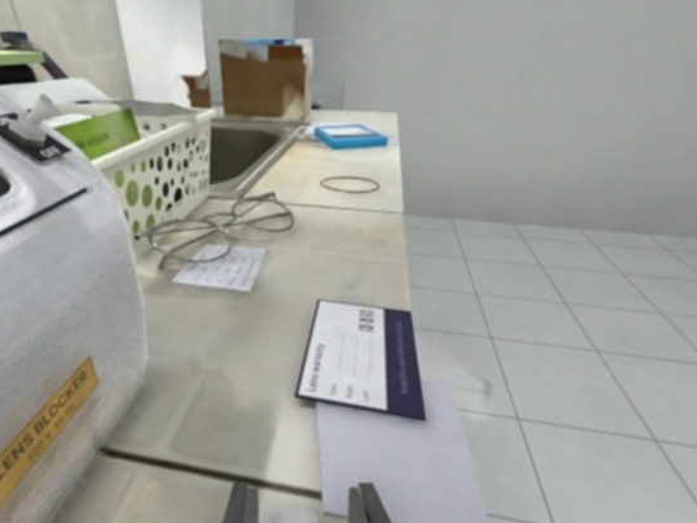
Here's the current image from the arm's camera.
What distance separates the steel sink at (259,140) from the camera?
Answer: 0.788 meters
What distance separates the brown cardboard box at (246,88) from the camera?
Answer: 0.830 meters
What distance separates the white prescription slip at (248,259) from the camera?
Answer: 0.288 meters
